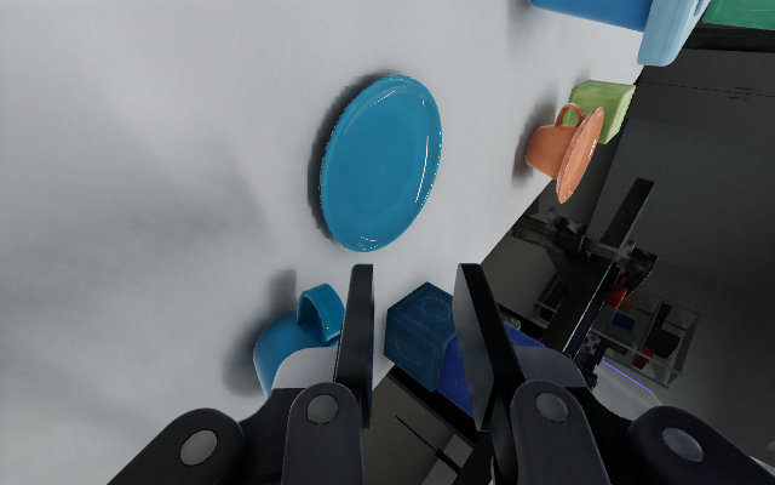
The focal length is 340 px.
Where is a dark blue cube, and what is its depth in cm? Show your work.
Pixel: (412, 343)
Opposite edges: (404, 370), (434, 286)
Size in the image = √((434 − 404)² + (370 − 286)²) = 89 px
True size ≈ 7.5 cm
Distance = focal length × true size ÷ size in the image = 340 × 7.5 ÷ 89 = 28.7 cm
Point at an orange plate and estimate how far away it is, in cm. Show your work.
Pixel: (587, 138)
Opposite edges: (557, 197), (602, 107)
Size in the image = √((602 − 557)² + (197 − 107)²) = 101 px
True size ≈ 9.7 cm
Distance = focal length × true size ÷ size in the image = 340 × 9.7 ÷ 101 = 32.7 cm
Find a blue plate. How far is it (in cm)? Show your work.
Pixel: (367, 152)
Opposite edges: (346, 248), (414, 79)
Size in the image = √((414 − 346)² + (248 − 79)²) = 182 px
True size ≈ 9.6 cm
Distance = focal length × true size ÷ size in the image = 340 × 9.6 ÷ 182 = 17.9 cm
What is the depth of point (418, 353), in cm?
25.9
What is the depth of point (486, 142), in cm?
28.1
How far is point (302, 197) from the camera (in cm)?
15.9
